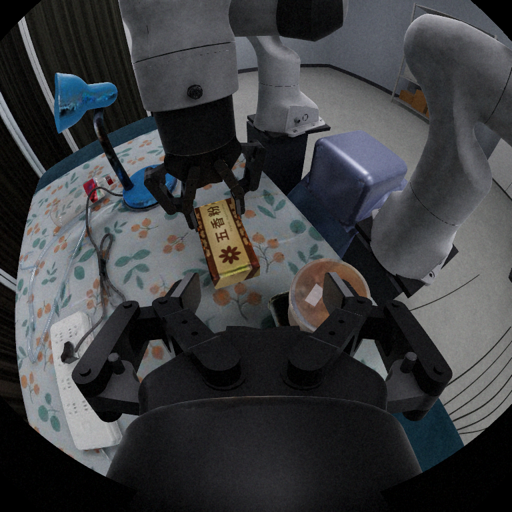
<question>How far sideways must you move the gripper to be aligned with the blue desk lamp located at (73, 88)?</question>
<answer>left: 29.6cm</answer>
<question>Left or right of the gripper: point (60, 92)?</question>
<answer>left</answer>
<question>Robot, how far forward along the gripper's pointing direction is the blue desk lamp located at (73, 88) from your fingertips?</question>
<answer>13.6cm</answer>
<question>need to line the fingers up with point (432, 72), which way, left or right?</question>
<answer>right</answer>
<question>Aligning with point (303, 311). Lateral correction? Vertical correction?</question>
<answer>right: 3.9cm; down: 4.5cm</answer>
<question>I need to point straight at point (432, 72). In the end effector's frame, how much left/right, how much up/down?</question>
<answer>right: 18.2cm; up: 20.9cm</answer>
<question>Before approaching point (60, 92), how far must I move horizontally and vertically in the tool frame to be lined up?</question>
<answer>left: 30.5cm; up: 24.3cm</answer>
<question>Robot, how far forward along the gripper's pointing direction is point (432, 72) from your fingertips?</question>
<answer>4.9cm</answer>
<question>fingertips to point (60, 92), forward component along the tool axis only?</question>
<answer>11.6cm</answer>
